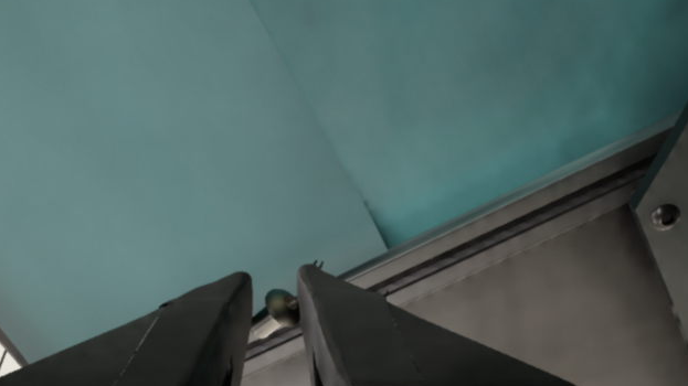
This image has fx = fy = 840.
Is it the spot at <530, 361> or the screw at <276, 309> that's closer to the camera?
The screw at <276, 309> sits closer.
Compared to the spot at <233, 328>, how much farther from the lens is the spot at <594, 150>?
149 mm.
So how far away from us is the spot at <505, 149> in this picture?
288 mm.
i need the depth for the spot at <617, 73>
It's about 281 mm away.
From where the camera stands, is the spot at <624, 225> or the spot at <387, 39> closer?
The spot at <387, 39> is closest.
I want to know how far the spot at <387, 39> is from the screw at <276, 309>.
Straight line: 131 mm.
